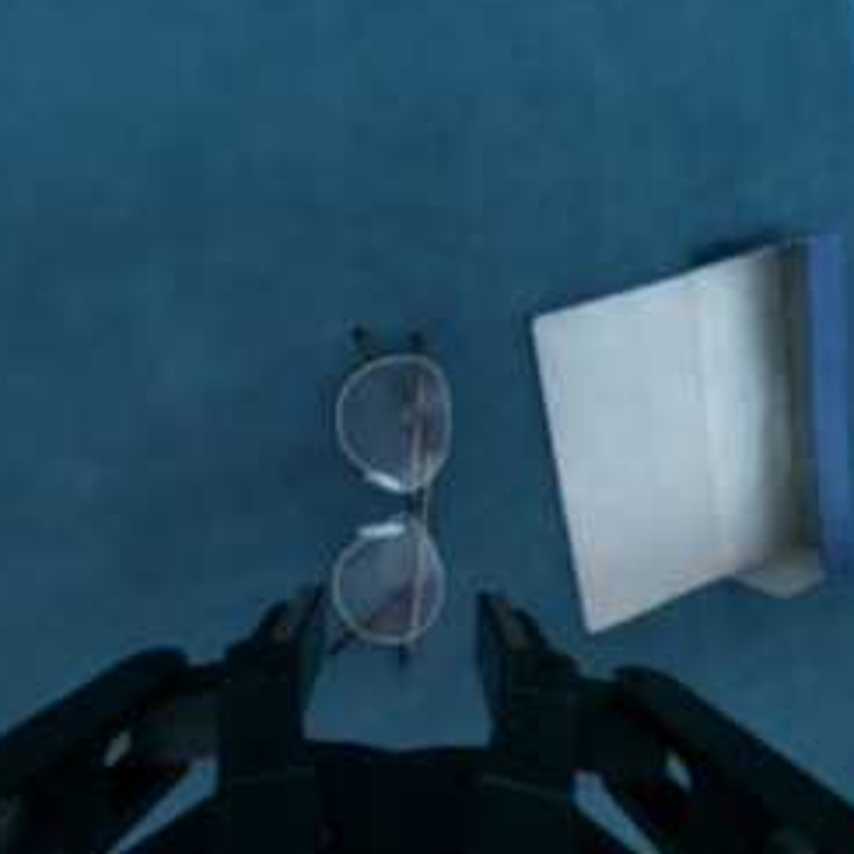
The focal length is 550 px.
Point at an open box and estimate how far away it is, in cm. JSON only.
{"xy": [656, 453], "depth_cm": 26.4}
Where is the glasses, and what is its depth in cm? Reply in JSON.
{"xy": [390, 586], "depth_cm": 22.3}
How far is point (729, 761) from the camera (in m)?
0.085
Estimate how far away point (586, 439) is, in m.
0.249
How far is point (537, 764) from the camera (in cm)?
7.5
